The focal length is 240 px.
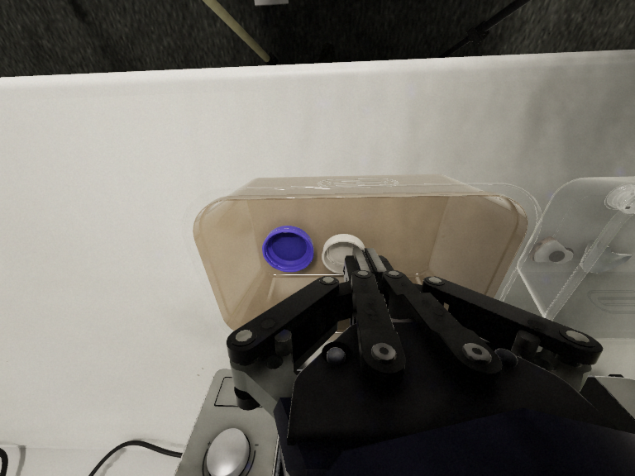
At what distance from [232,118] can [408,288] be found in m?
0.139

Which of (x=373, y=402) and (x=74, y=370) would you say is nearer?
(x=373, y=402)

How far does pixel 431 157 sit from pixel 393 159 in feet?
0.080

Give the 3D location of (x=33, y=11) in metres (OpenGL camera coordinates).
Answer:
(-0.961, 0.765, -0.798)

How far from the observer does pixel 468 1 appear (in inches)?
29.64

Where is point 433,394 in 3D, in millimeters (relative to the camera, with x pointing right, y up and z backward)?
(30, -40, -61)

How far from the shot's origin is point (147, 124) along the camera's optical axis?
5.80 inches

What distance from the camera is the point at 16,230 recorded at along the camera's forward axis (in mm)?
193

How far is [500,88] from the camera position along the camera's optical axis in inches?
5.21

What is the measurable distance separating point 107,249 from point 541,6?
4.245 feet

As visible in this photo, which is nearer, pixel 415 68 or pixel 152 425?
pixel 415 68

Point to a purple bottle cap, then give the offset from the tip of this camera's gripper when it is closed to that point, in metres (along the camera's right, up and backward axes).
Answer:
(279, 250), offset (-0.062, 0.006, -0.024)

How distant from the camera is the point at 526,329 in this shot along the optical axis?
0.276ft

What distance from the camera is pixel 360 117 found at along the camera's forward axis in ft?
0.466

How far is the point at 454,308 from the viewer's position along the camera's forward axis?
4.34 inches

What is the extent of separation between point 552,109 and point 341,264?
15.7 centimetres

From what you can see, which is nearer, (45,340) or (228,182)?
(228,182)

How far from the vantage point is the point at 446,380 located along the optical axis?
64 millimetres
